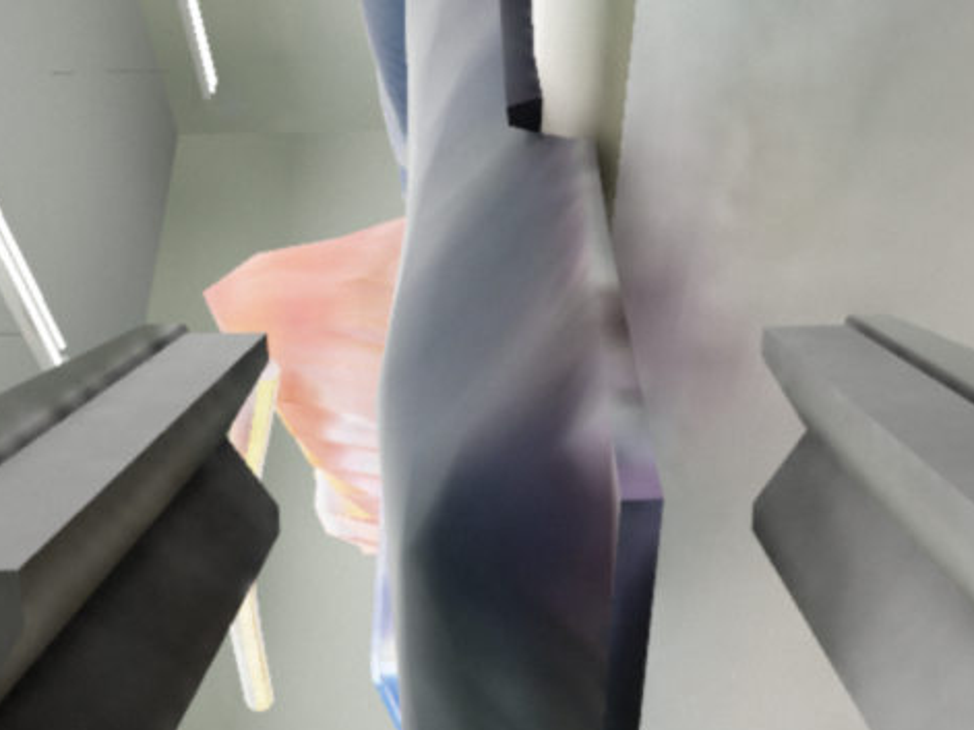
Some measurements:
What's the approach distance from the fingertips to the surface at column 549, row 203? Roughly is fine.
~2 cm
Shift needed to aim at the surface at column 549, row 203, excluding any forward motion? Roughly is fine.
right: 0 cm, then up: 2 cm
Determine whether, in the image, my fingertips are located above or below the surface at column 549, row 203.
below
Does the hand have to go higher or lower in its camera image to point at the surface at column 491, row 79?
up
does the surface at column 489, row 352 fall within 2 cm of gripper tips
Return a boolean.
true
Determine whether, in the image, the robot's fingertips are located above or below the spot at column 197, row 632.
above
